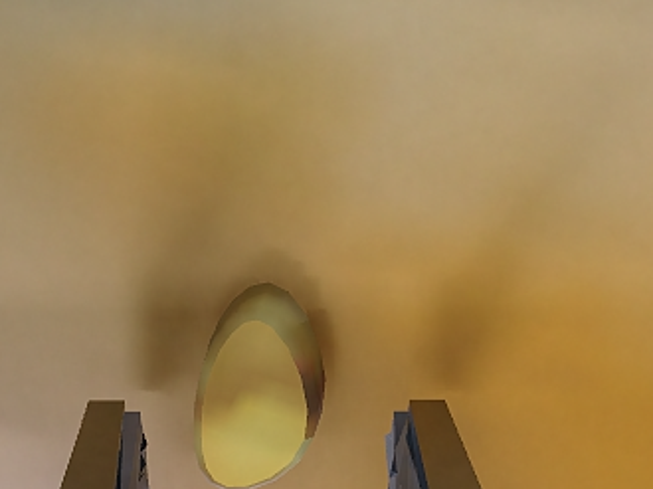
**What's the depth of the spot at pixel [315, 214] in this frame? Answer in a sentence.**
Relative to the camera, the spot at pixel [315, 214] sits at a depth of 17.9 centimeters.

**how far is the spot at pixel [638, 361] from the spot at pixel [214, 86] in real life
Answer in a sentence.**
The straight-line distance between the spot at pixel [214, 86] and the spot at pixel [638, 361] is 6.7 centimeters.

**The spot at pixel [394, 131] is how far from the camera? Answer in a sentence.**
The camera's distance to the spot at pixel [394, 131] comes out to 17.5 centimeters.

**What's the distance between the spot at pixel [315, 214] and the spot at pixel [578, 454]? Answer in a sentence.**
The 3D distance between the spot at pixel [315, 214] and the spot at pixel [578, 454] comes to 5.1 centimeters.

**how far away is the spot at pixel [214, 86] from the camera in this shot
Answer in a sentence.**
The spot at pixel [214, 86] lies at roughly 17.1 centimeters from the camera.

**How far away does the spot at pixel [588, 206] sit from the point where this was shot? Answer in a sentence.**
In camera coordinates, the spot at pixel [588, 206] has a depth of 18.1 centimeters.

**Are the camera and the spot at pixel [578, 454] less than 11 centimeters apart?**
No.

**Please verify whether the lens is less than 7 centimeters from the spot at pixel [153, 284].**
No.

